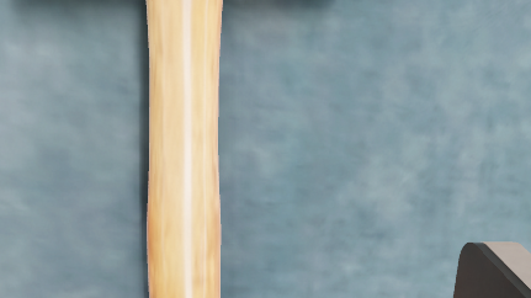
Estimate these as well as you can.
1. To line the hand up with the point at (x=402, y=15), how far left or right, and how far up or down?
Right 7.5 centimeters and up 3.0 centimeters.
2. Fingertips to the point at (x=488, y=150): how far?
17.6 centimeters.
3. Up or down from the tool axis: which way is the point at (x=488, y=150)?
Down.
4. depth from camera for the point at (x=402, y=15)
23.0 centimeters.
